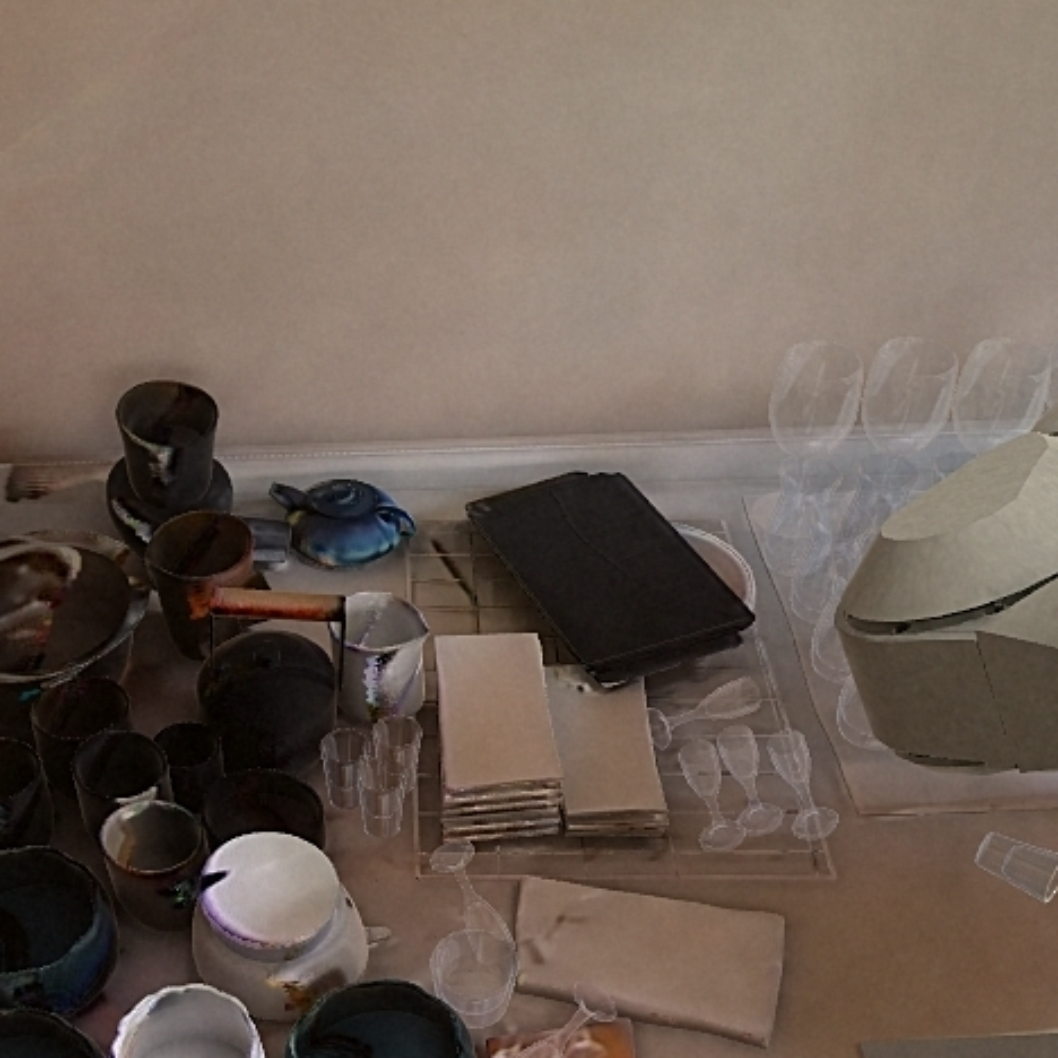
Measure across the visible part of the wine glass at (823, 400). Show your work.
Actual size ≈ 6.6 cm
Edges: (773, 390), (858, 407)
Apparent size = √((858 − 773)² + (407 − 390)²) = 87 px
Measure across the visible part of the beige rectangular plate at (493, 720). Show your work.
Actual size ≈ 7.5 cm
Edges: (438, 714), (547, 705)
Apparent size = √((547 − 438)² + (714 − 705)²) = 109 px
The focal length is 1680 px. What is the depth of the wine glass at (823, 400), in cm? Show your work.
Depth = focal length × actual size ÷ apparent size = 1680 × 6.6 ÷ 87 = 127.4 cm
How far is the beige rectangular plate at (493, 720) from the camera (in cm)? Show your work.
Depth = focal length × actual size ÷ apparent size = 1680 × 7.5 ÷ 109 = 115.6 cm
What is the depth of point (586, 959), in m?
1.057
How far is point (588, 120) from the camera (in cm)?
122.9
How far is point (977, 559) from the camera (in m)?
0.666
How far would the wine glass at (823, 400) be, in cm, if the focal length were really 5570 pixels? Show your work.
Depth = focal length × actual size ÷ apparent size = 5570 × 6.6 ÷ 87 = 422.6 cm
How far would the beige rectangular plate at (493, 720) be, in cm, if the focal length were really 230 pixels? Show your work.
Depth = focal length × actual size ÷ apparent size = 230 × 7.5 ÷ 109 = 15.8 cm
